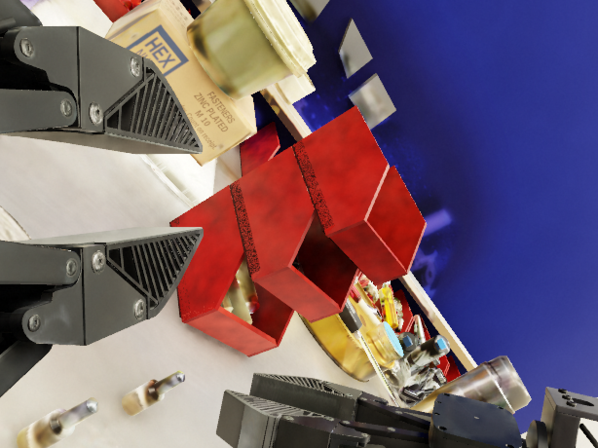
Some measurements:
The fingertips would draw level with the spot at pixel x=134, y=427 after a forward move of 123 mm.
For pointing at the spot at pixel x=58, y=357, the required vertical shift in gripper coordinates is down.
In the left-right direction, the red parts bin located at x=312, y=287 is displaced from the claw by 6 mm to the right.
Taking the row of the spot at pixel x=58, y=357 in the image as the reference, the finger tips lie above it.
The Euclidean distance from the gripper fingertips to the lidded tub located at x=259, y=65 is 403 mm.
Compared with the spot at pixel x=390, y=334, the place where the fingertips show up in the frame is higher.
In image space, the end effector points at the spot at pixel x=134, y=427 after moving down.
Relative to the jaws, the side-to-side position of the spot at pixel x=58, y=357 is 117 mm to the left.
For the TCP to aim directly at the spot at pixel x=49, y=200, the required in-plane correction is 170 mm to the left and 5 mm down.
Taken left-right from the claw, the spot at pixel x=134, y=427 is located 85 mm to the left.
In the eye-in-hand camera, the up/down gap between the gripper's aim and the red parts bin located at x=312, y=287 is 83 mm down.
